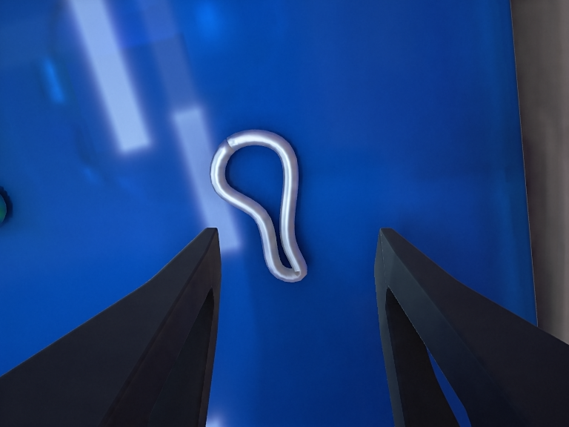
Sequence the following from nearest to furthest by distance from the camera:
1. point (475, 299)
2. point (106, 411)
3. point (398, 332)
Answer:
1. point (106, 411)
2. point (475, 299)
3. point (398, 332)

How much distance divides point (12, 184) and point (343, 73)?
0.10 meters

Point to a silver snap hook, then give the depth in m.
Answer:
(292, 186), 0.140 m

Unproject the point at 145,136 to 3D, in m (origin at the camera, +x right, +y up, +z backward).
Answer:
(-0.038, 0.021, -0.140)

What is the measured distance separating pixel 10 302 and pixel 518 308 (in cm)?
15.2

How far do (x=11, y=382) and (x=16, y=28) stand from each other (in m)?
0.10

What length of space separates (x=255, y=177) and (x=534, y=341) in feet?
0.29

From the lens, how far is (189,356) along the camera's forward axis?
4.29 inches

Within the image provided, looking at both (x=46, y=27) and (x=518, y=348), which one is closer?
(x=518, y=348)

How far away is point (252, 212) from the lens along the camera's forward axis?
14.2 centimetres

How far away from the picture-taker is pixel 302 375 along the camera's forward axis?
0.529 ft

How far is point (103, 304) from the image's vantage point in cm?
15.3

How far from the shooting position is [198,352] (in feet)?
0.36

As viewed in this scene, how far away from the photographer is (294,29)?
0.438ft

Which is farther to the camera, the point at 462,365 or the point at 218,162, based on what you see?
the point at 218,162

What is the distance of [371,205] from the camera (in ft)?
0.48

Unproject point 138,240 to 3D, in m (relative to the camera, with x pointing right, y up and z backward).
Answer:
(-0.042, -0.008, -0.148)

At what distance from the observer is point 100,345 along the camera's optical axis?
0.07 meters
